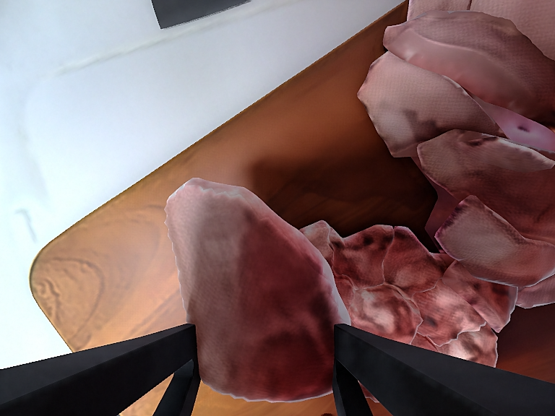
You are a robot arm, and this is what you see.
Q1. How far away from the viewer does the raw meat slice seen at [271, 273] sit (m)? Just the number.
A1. 0.073

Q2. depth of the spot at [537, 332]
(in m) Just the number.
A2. 0.144

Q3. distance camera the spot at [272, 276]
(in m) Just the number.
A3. 0.073

